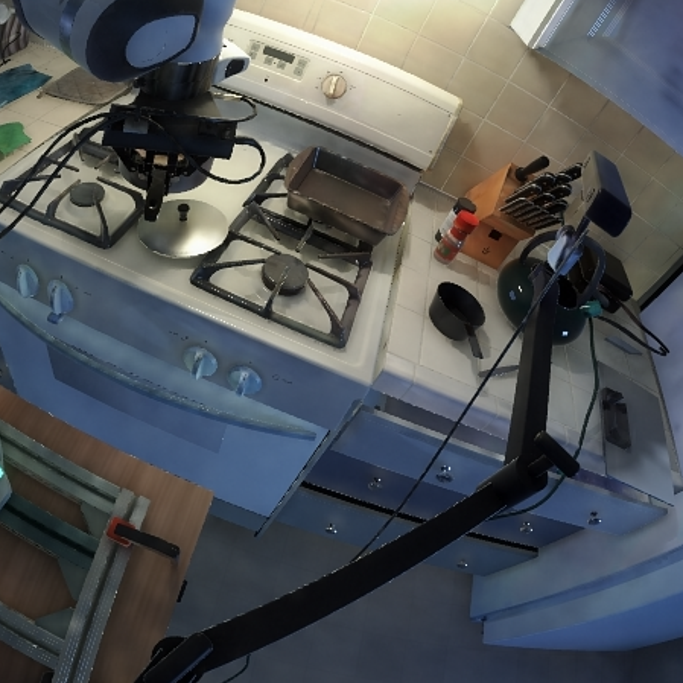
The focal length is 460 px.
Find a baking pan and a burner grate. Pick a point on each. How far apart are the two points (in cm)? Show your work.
Baking pan: at (362, 201), depth ≈ 92.2 cm
Burner grate: at (198, 276), depth ≈ 64.1 cm
Gap in the image plane ≈ 29.7 cm
Depth gap = 92.2 - 64.1 = 28.1 cm
Distance = sqrt(gap in the image plane^2 + depth gap^2) = sqrt(29.7^2 + 28.1^2) = 40.9 cm
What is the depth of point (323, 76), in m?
0.852
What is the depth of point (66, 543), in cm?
40.0
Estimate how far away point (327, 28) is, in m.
0.864
